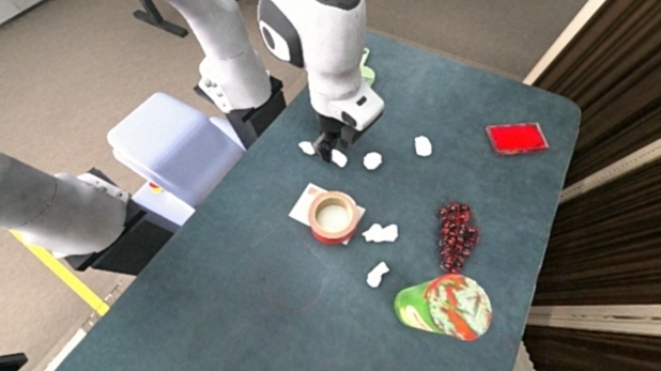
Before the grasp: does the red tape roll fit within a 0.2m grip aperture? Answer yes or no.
yes
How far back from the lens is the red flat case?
Somewhere near 0.603m.
